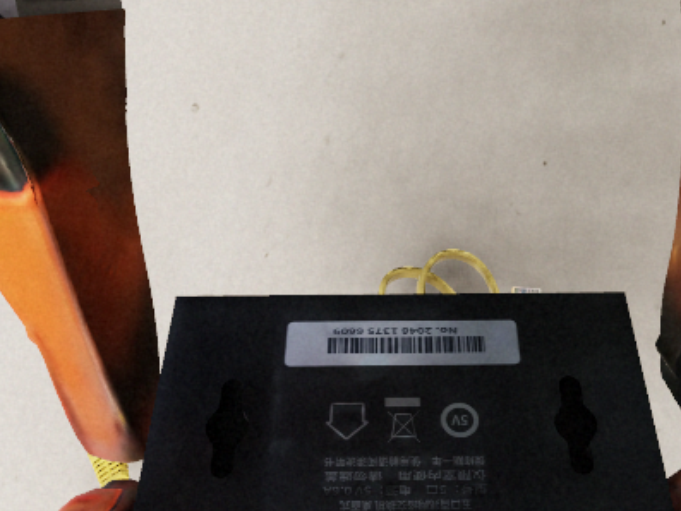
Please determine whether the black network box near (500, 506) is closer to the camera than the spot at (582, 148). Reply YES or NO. YES.
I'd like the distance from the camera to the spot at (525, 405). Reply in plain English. The picture puts the spot at (525, 405) at a depth of 11.5 centimetres.
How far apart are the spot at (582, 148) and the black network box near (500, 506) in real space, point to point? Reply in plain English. A string stretched from the spot at (582, 148) to the black network box near (500, 506) would measure 20.6 centimetres.
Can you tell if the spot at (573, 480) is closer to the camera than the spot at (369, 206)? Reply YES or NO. YES.
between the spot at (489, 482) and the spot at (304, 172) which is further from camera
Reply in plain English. Comparing the spot at (304, 172) and the spot at (489, 482), the more distant object is the spot at (304, 172).
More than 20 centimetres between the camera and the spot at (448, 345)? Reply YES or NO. NO.
